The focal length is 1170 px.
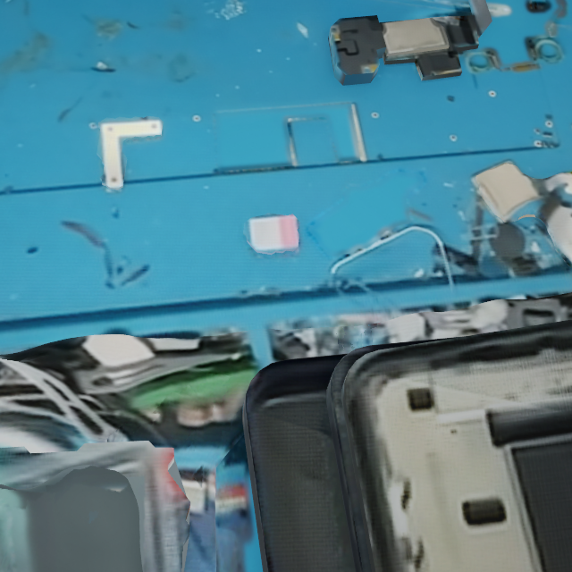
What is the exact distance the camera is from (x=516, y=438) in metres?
0.239

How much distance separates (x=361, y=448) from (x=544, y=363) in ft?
0.142

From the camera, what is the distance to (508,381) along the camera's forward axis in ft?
0.802

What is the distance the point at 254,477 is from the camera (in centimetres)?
25.0

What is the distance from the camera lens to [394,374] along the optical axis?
24.4cm

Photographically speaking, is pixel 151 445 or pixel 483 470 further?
pixel 151 445

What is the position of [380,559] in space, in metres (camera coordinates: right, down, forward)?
(0.018, 0.053, 0.229)

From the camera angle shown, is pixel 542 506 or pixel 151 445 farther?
pixel 151 445

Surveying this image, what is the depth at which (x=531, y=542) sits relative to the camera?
0.231 meters

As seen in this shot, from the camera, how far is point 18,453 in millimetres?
256

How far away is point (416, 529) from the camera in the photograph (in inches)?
9.10

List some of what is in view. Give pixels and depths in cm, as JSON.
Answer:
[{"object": "grey translucent container", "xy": [172, 521], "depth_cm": 25.4}]

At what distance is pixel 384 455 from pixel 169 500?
0.051 meters

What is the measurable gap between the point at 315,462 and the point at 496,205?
9.7cm

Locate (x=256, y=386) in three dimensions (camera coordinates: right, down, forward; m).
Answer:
(-0.007, 0.022, 0.255)

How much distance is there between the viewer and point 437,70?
323mm

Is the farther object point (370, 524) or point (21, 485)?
point (21, 485)
